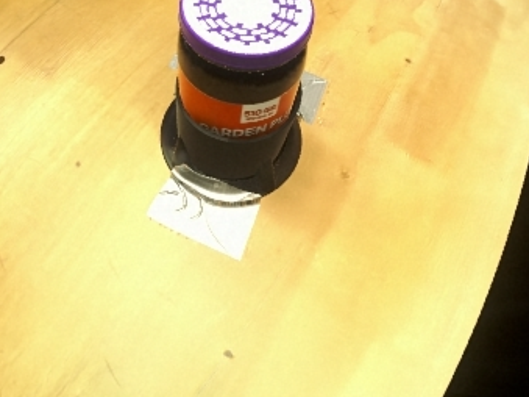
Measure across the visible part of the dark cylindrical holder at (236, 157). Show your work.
Real span ~ 10.6 cm
Edges: (160, 136), (302, 139)
Apparent span = sqrt((302 - 160)**2 + (139 - 136)**2) = 142 px
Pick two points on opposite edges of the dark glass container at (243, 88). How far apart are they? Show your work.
Real span ~ 6.3 cm
Edges: (179, 80), (294, 95)
Apparent span = sqrt((294 - 179)**2 + (95 - 80)**2) = 116 px
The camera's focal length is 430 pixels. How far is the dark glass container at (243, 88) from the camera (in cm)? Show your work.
Distance from the camera = focal length * real span / apparent span = 430 * 6.3 / 116 = 23.4 cm
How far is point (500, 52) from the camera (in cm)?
40.6
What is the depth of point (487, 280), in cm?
29.1
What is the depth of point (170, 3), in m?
0.369
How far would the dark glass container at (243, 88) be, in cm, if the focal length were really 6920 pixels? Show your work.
Distance from the camera = focal length * real span / apparent span = 6920 * 6.3 / 116 = 375.8 cm
